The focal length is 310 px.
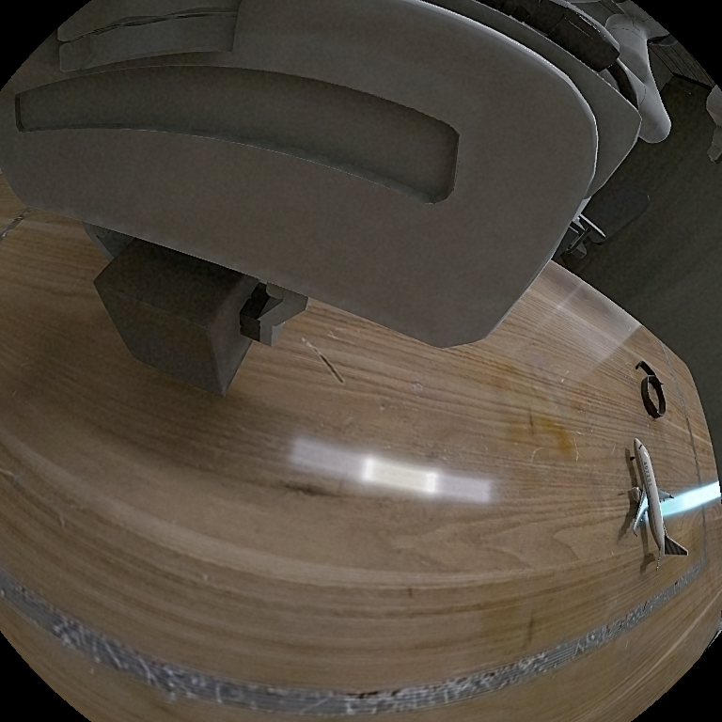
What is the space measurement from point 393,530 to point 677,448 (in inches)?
19.38

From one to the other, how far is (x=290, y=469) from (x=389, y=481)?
0.180 feet

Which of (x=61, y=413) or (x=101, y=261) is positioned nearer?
(x=61, y=413)

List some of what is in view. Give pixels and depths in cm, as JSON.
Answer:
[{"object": "toy airplane", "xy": [651, 502], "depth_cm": 19.3}]

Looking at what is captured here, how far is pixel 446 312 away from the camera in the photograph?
0.072 meters

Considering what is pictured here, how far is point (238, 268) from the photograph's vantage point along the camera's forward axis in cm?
7.6

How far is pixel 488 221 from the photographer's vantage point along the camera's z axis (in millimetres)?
50

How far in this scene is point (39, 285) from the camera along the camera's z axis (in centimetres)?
14.4

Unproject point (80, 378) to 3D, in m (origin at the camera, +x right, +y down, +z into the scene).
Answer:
(-0.168, 0.010, 0.132)

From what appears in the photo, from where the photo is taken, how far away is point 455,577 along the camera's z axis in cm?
14.2

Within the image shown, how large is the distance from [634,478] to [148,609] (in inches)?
16.37

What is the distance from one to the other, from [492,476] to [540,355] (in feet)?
0.452

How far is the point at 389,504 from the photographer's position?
156 mm

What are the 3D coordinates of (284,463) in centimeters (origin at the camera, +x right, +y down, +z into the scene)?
(-4.0, 5.3, 15.1)

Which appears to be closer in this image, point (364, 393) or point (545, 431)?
point (364, 393)

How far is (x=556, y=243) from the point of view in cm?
5.0

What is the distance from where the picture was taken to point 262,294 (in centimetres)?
11.4

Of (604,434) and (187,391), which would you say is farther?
(604,434)
